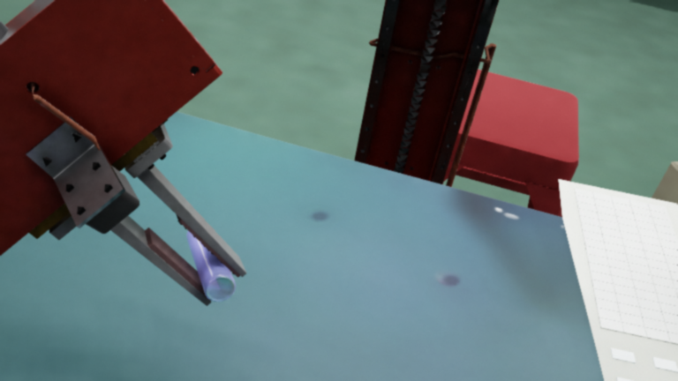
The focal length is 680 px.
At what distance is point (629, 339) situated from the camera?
0.52 meters

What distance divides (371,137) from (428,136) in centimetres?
8.8

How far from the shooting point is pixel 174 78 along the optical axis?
0.33 metres

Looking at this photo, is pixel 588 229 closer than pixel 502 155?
Yes

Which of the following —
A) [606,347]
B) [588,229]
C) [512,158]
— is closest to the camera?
[606,347]

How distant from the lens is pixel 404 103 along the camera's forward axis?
3.238ft

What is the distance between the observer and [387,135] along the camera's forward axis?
3.363ft

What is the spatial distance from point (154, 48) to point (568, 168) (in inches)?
41.06

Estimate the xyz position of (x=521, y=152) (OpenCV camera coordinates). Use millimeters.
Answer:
(333, -70, 1235)

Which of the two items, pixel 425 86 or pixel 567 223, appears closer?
pixel 567 223

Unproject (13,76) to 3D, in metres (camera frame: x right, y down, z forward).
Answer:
(-0.145, -0.051, 0.300)

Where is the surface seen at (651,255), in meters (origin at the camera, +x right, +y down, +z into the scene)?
(0.280, 0.058, 0.606)

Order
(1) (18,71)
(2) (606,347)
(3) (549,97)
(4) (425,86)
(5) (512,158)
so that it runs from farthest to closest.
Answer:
(3) (549,97) → (5) (512,158) → (4) (425,86) → (2) (606,347) → (1) (18,71)

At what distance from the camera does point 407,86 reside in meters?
0.97

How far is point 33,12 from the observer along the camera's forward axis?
30.4 centimetres

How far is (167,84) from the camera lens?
0.33 meters

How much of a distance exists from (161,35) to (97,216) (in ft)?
0.29

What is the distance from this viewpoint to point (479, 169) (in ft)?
4.19

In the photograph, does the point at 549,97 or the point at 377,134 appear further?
the point at 549,97

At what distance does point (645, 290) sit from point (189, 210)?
1.310 ft

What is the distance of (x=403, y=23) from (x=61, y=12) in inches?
26.25

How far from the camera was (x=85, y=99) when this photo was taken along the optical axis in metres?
0.32

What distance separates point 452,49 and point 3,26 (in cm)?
69.9
